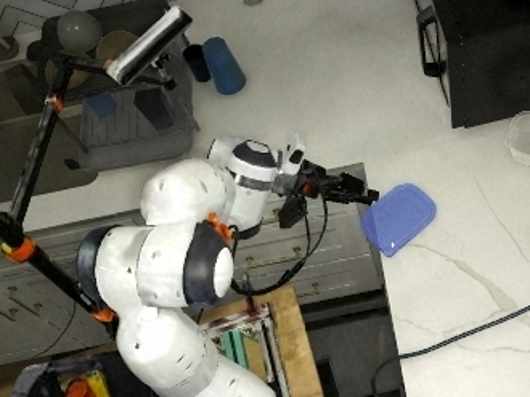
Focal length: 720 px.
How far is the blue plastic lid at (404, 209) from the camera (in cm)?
161.0
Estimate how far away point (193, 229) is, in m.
1.00
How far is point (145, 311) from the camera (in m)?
0.99
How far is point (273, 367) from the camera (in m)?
1.60
